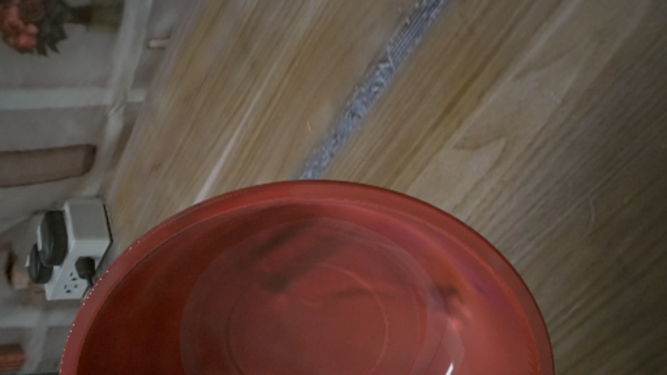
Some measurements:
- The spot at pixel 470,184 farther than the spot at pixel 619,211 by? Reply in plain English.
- Depth difference is 3.0 inches.
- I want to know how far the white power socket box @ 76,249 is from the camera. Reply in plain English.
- Around 35.2 inches.
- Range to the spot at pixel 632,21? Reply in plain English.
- The camera is 13.6 inches from the spot at pixel 632,21.
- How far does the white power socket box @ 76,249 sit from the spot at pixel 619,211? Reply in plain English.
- 27.3 inches or so.
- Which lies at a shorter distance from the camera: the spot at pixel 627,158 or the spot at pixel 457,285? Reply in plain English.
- The spot at pixel 457,285.
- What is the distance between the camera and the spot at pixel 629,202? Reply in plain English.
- The spot at pixel 629,202 sits about 13.6 inches away.
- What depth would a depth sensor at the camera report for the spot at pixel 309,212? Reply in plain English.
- 10.9 inches, roughly.
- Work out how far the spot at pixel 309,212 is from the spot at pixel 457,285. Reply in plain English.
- About 2.4 inches.
